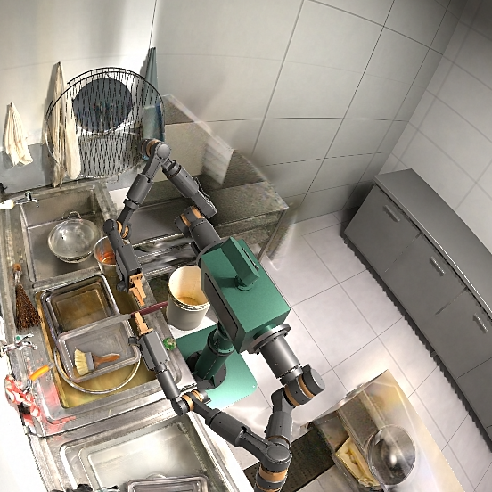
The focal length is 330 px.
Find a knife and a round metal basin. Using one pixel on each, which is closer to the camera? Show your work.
Knife: at (120, 318), depth ~ 88.6 cm
Round metal basin: at (127, 380), depth ~ 115.8 cm
Compare the depths: 88.6 < 115.8
Closer: knife
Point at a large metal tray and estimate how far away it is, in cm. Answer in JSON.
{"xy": [63, 303], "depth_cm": 127.3}
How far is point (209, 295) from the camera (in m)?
1.240
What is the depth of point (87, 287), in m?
1.337
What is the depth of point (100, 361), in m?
1.188
